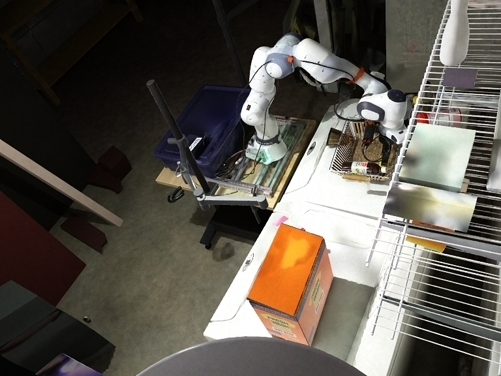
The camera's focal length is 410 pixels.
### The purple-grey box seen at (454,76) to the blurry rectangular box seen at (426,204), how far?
About 39.9 cm apart.

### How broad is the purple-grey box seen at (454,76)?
It measures about 4.7 cm.

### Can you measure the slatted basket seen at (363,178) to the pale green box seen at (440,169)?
~76.4 cm

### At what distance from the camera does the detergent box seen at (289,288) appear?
I'd estimate 124.3 cm.

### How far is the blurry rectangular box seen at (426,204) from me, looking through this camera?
Close to 79.7 cm.

